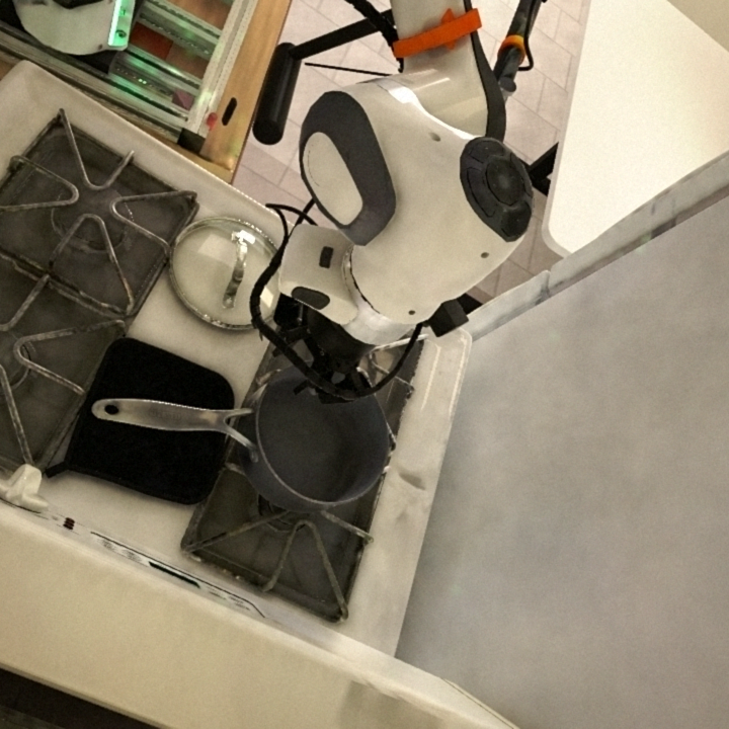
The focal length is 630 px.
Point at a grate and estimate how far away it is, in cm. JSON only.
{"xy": [13, 161], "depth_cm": 76.3}
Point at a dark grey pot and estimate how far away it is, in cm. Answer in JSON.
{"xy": [272, 444], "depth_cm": 76.4}
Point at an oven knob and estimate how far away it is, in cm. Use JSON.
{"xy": [18, 490], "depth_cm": 44.7}
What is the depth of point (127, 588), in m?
0.42
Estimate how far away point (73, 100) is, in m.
0.85
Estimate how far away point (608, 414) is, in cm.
68.8
